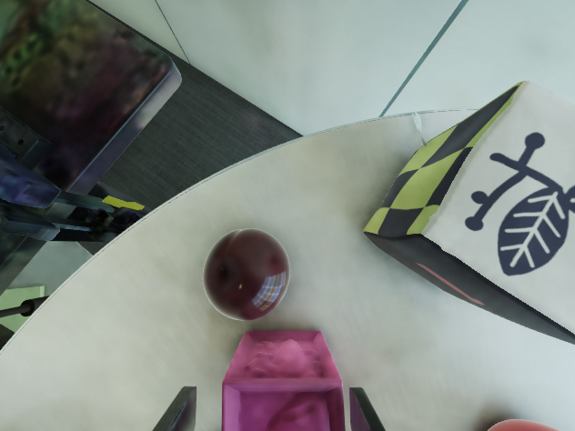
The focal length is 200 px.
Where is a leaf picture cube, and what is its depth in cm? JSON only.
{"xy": [474, 189], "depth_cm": 8.0}
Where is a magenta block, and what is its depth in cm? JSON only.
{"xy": [284, 394], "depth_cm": 9.8}
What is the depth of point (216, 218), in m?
0.160
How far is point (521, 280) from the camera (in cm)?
7.5
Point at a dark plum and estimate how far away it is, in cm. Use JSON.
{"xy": [242, 265], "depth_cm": 10.5}
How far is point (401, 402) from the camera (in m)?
0.143
